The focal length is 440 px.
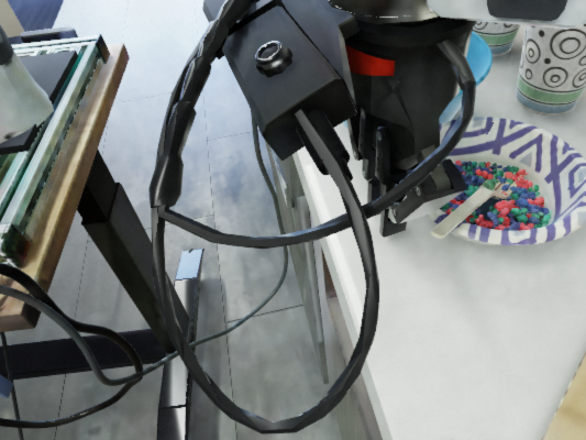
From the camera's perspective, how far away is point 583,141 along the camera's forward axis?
41.7 cm

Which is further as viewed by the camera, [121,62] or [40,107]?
[121,62]

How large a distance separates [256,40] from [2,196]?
0.46 metres

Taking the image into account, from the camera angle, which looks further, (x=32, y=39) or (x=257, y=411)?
(x=257, y=411)

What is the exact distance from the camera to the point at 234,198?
1.67 metres

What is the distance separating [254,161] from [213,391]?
167.6cm

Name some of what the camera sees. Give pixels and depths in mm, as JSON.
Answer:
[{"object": "purple patterned paper bowl", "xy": [571, 191], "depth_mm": 343}, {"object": "beige utensil", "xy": [481, 197], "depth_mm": 341}, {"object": "cable", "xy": [91, 360], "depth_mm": 525}]

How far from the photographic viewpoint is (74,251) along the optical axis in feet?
5.18

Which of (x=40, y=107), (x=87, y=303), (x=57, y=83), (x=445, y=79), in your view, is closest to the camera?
(x=445, y=79)

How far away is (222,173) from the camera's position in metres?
1.78

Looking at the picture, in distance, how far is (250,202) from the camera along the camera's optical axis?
1.65 meters

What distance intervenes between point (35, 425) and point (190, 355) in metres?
0.73

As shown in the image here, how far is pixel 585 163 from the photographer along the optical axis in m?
0.34

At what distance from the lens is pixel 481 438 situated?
0.26 m

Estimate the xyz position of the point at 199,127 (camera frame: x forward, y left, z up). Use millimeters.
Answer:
(2017, 425, 423)

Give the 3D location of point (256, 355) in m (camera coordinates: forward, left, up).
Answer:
(1.235, 0.101, -0.380)

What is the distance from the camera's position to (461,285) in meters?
0.33

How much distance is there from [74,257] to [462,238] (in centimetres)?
151.1
